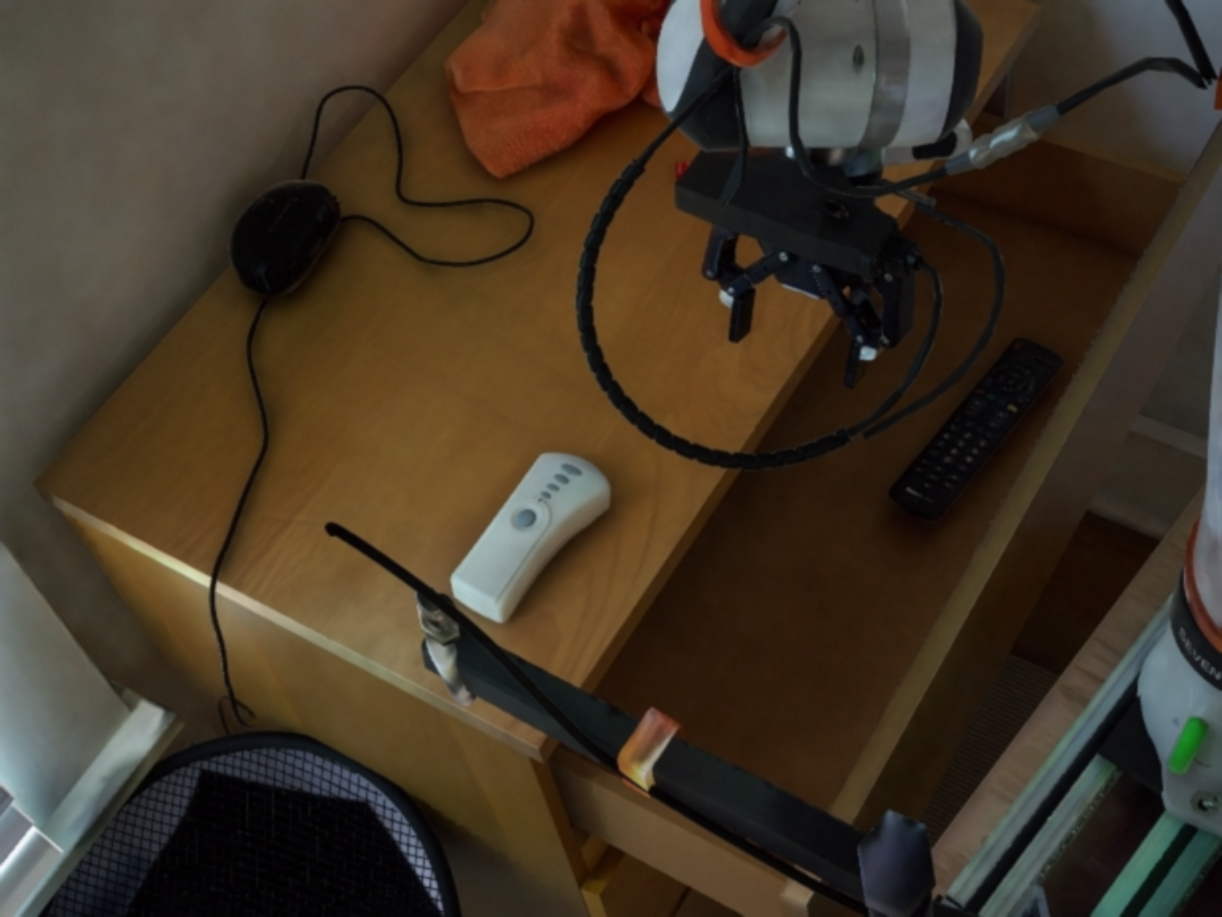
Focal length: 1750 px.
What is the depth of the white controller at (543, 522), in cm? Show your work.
True size ≈ 13.6 cm
Endpoints: (477, 612), (589, 461)
Size in the image = √((589 − 477)² + (612 − 461)²) = 188 px
Depth = focal length × true size / size in the image = 1750 × 13.6 / 188 = 126.6 cm
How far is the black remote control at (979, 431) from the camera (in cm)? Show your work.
True size ≈ 5.1 cm
Endpoints: (953, 410), (997, 446)
Size in the image = √((997 − 953)² + (446 − 410)²) = 57 px
Depth = focal length × true size / size in the image = 1750 × 5.1 / 57 = 156.6 cm
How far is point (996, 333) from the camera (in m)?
1.591
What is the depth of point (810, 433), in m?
1.553
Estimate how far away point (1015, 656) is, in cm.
200.3
